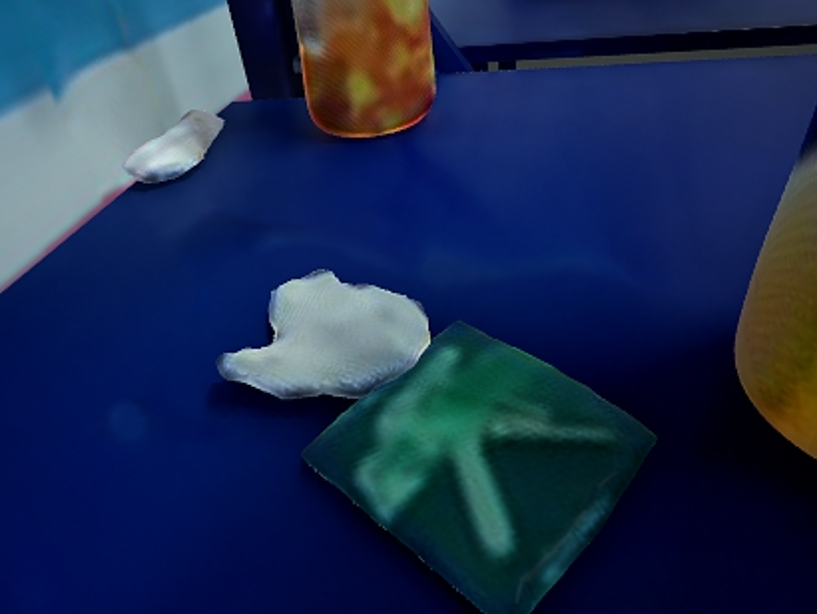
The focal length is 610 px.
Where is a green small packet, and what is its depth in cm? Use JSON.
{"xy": [525, 505], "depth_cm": 11.3}
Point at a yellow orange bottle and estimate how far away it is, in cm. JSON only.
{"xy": [357, 88], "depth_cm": 25.9}
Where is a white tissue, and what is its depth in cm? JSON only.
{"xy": [180, 152], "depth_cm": 27.3}
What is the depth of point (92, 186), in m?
0.33
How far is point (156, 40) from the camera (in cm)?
37.5
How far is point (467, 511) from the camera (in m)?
0.11
